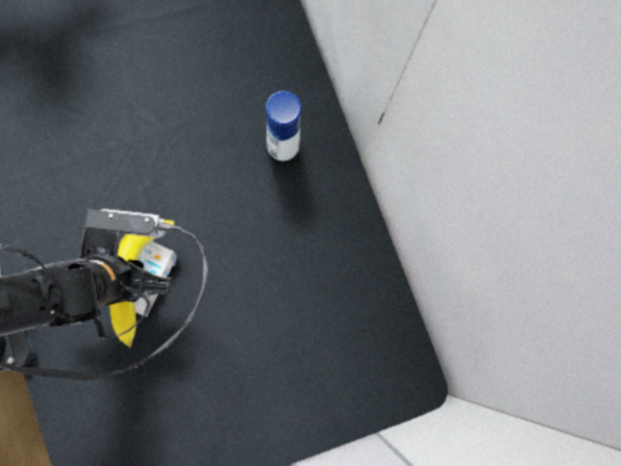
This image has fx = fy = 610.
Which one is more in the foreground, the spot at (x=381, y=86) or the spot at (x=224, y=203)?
The spot at (x=381, y=86).
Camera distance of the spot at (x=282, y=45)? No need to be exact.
About 102 cm.
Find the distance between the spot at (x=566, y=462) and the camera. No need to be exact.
About 52 cm.
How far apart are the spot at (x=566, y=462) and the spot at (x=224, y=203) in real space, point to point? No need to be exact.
About 62 cm.
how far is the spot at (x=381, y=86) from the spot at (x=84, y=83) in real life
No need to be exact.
About 51 cm.
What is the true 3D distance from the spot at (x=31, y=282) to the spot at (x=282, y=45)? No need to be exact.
About 61 cm.
